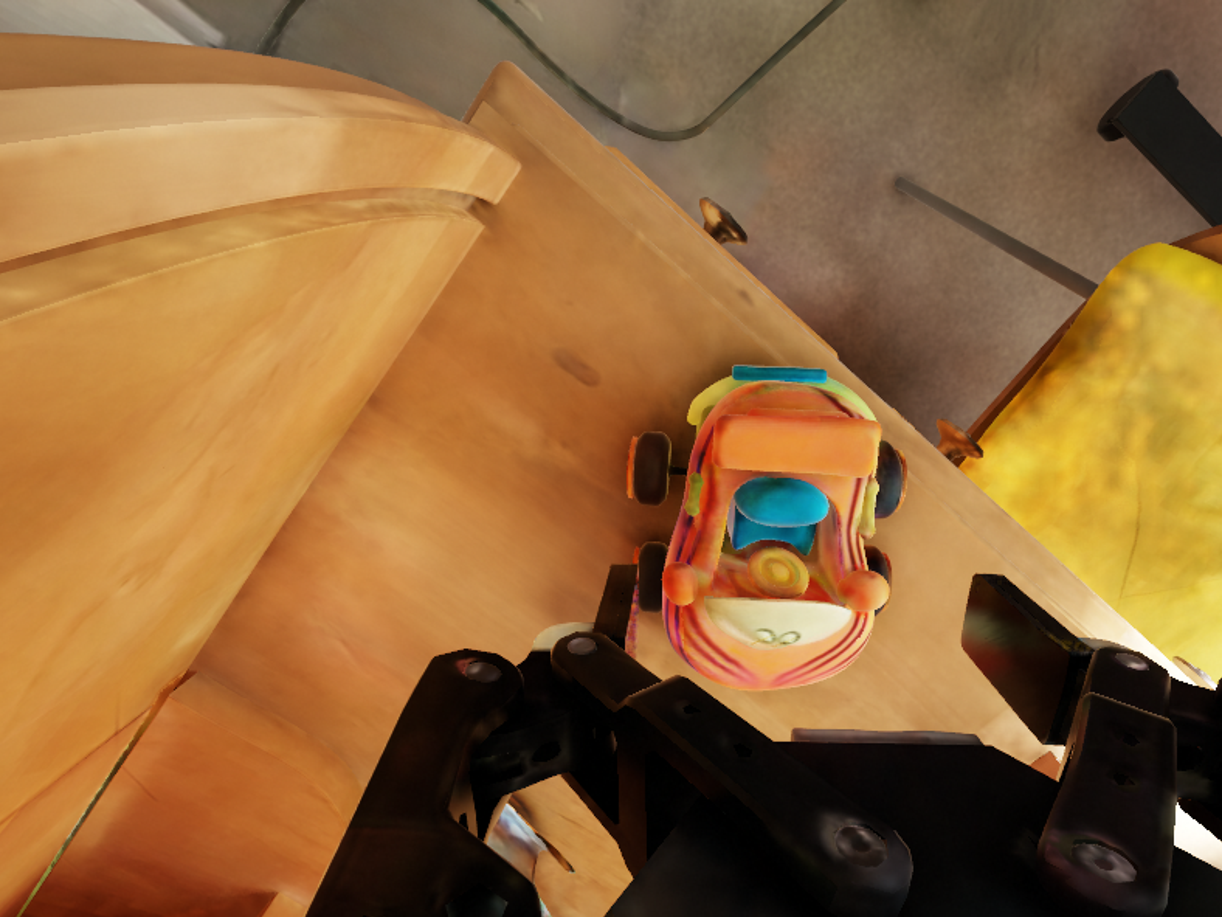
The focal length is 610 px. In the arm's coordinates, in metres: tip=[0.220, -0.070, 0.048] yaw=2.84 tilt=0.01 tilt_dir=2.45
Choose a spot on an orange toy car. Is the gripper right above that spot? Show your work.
Orange toy car: pixel (765, 564)
Spot straight below the gripper: (771, 525)
Gap right in the image ≈ -0.002 m
Gap up in the image ≈ -0.012 m
Image right, in the arm's axes = (cos(yaw), sin(yaw)) = (cos(2.84), sin(2.84)) = (-0.955, 0.297)
Image up, in the arm's axes = (-sin(yaw), cos(yaw)) = (-0.297, -0.955)
Move = gap right * image right + gap up * image up = -0.002 * (-0.955, 0.297) + (-0.012) * (-0.297, -0.955) = (0.005, 0.011) m
New position = tip + move = (0.220, -0.070) + (0.005, 0.011) = (0.225, -0.059) m
Length of the move = sqrt(0.005^2 + 0.011^2) = 0.012 m
Lined up (within 0.02 m)? 0.012 < 0.02, so yes
